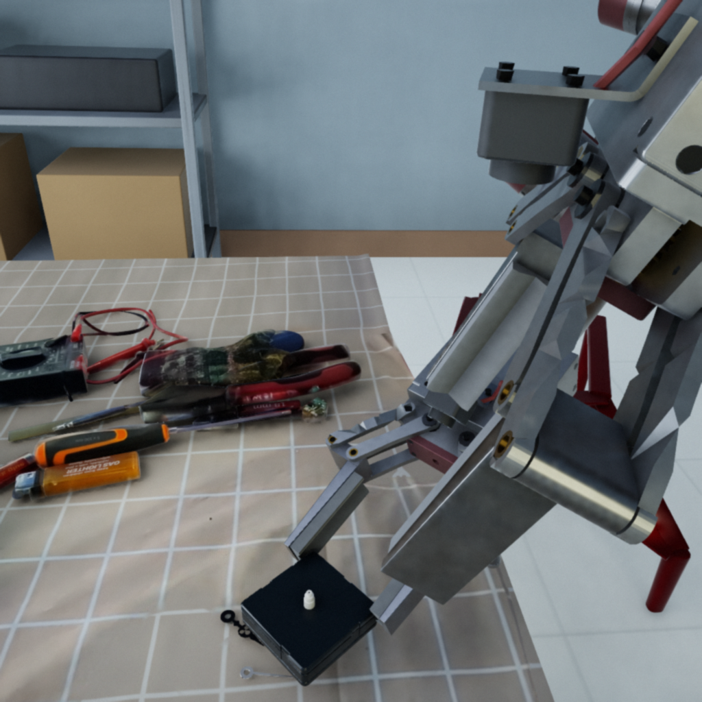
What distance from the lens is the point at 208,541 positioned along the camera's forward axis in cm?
45.8

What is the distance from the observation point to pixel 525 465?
0.390 ft

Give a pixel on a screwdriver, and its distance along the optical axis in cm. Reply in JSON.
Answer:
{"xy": [79, 448], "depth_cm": 50.9}

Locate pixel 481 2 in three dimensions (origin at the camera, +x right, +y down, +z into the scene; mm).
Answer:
(390, -1042, 1913)

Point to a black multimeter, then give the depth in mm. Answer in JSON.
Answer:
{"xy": [62, 362], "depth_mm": 607}

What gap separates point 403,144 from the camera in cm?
211.0

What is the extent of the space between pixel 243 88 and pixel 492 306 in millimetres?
1960

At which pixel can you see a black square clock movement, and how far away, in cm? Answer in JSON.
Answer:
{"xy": [320, 613], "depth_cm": 35.2}

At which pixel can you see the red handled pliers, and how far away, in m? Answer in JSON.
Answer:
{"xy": [193, 402], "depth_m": 0.562}

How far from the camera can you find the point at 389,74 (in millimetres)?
1995

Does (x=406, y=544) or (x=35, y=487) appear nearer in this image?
(x=406, y=544)

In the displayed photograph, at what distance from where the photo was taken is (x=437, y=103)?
205.1 cm

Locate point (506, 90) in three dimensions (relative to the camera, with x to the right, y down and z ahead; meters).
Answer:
(0.036, -0.060, 0.147)

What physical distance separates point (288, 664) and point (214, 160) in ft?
6.44

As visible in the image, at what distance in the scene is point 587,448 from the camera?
0.415 ft

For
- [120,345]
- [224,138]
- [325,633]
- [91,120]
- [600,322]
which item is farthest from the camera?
[224,138]

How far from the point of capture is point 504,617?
408 mm

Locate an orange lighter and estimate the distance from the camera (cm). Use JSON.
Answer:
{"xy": [112, 465], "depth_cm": 50.5}

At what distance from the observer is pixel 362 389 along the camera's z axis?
2.056 feet

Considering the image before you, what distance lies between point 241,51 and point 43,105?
1.983 ft

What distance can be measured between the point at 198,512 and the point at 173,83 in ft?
5.45

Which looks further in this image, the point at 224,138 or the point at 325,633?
the point at 224,138
